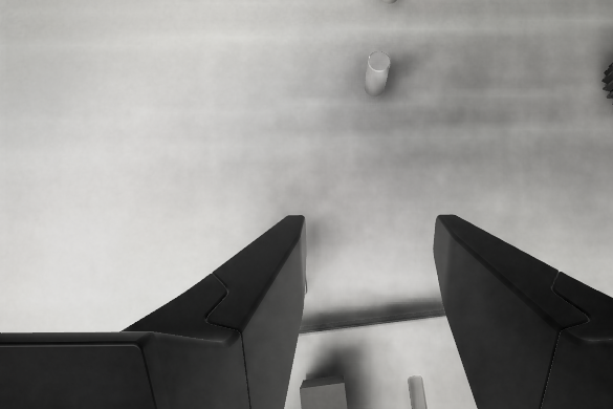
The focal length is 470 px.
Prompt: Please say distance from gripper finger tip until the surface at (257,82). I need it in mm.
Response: 91

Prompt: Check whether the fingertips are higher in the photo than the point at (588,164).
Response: no

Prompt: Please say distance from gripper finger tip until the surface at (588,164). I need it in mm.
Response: 104

